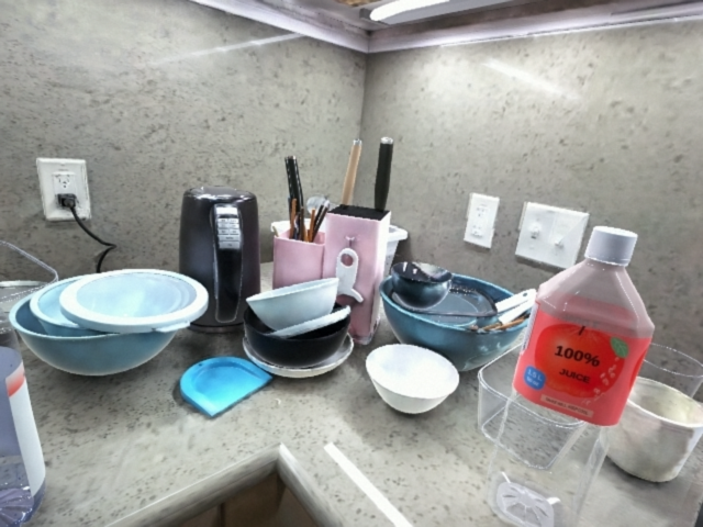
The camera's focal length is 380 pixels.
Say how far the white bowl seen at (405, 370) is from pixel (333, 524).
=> 252 mm.
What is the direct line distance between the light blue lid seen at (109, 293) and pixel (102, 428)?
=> 181 mm.
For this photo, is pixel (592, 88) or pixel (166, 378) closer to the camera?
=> Pixel (166, 378).
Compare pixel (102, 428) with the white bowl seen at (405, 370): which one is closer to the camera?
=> Pixel (102, 428).
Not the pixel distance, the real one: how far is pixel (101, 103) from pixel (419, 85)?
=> 705 mm.
